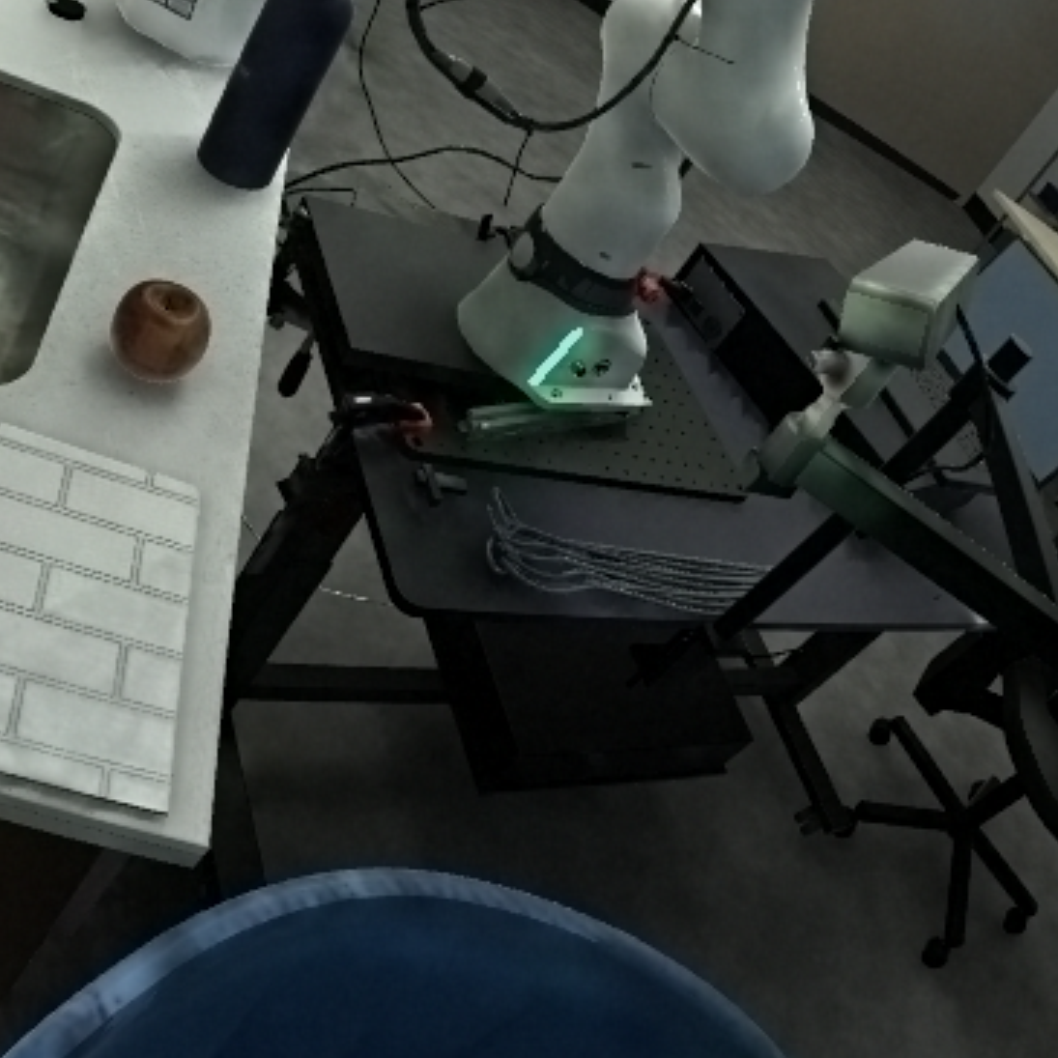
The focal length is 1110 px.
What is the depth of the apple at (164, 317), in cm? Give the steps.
Real span ≈ 6.5 cm
Endpoints: (144, 379), (176, 284)
Apparent span = √((176 − 144)² + (379 − 284)²) = 100 px
Distance from the camera = focal length × real span ÷ apparent span = 1110 × 6.5 ÷ 100 = 72.2 cm
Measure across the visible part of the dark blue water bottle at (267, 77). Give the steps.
Real span ≈ 6.9 cm
Endpoints: (238, 63), (312, 100)
Apparent span = √((312 − 238)² + (100 − 63)²) = 83 px
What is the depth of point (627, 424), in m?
1.188
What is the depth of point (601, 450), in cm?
112.7
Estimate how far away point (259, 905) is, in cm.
51.3
